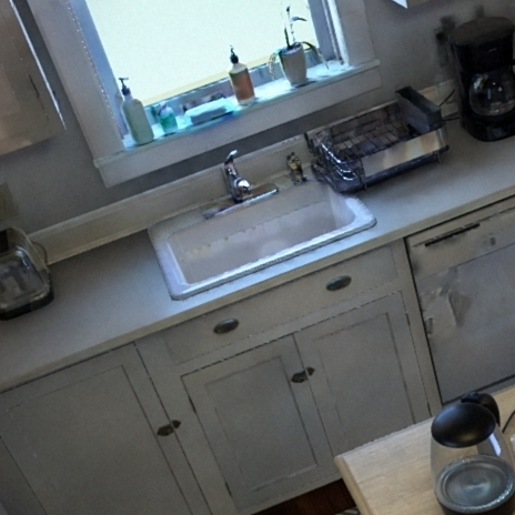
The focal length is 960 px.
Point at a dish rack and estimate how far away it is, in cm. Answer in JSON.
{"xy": [379, 152], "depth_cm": 289.8}
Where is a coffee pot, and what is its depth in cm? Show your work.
Position in the image: (483, 92)
Edge pixels: (493, 71), (509, 109)
Apparent size = √((509 − 493)² + (109 − 71)²) = 41 px
True size ≈ 12.8 cm
Distance from the camera = focal length × true size / apparent size = 960 × 12.8 / 41 = 299.7 cm
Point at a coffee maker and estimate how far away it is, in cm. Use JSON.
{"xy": [484, 47], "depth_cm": 290.1}
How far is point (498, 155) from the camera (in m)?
2.94
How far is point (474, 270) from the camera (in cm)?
293.7
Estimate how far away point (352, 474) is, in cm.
198.8
